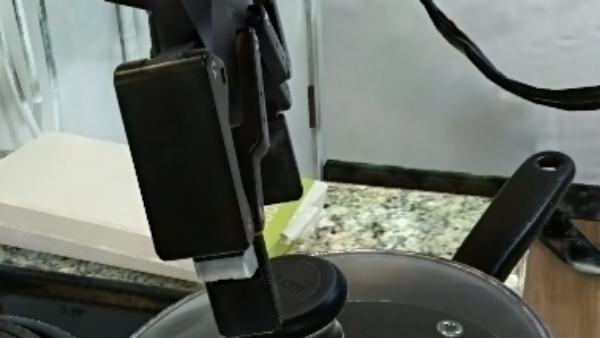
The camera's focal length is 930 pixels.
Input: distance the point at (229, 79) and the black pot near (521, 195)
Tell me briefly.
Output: Roughly 31.5 cm in a straight line.
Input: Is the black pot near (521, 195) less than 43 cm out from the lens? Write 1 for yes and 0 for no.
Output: 0
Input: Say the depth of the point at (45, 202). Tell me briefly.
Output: Close to 77.1 cm.
